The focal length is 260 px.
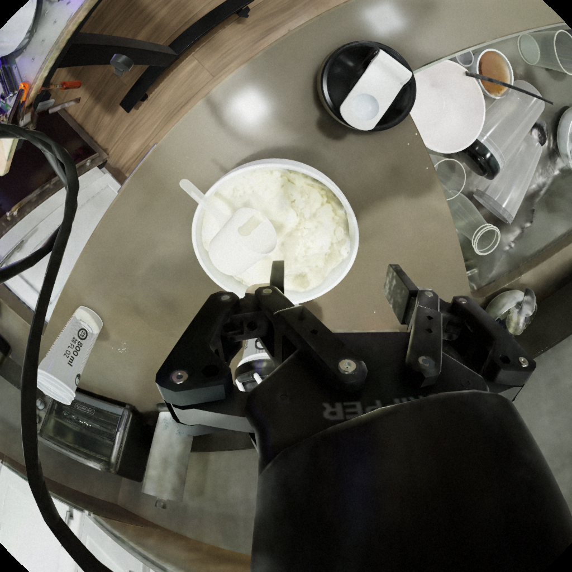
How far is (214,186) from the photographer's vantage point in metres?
0.212

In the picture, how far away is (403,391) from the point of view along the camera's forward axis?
0.231ft

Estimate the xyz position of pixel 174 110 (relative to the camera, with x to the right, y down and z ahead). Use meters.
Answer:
(-0.505, -0.790, 0.939)

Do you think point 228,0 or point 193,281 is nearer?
point 193,281

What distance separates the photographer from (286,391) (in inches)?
2.85

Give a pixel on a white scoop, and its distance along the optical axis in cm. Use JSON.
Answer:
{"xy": [263, 242], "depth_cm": 24.7}

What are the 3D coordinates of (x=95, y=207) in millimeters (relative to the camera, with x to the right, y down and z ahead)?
(-802, -330, 879)

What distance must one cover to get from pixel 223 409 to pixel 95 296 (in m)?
0.478

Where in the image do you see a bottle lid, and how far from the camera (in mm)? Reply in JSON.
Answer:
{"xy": [361, 99], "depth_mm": 179}

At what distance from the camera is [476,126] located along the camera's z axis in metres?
0.294

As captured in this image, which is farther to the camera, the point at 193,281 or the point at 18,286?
the point at 18,286

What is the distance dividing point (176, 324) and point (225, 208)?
0.288 metres

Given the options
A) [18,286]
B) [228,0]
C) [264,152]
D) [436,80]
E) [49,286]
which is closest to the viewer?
[49,286]

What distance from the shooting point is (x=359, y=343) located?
0.301 ft

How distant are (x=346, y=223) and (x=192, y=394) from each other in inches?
8.85

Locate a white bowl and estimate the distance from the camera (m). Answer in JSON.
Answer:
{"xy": [313, 294], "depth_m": 0.298}

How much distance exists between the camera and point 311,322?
0.091 m

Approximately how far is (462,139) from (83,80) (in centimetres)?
157.0

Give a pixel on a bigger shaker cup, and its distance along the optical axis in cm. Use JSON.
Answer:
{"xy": [57, 373], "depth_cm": 31.5}

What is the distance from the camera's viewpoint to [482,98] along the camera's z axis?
253mm

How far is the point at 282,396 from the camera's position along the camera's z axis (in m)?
0.071
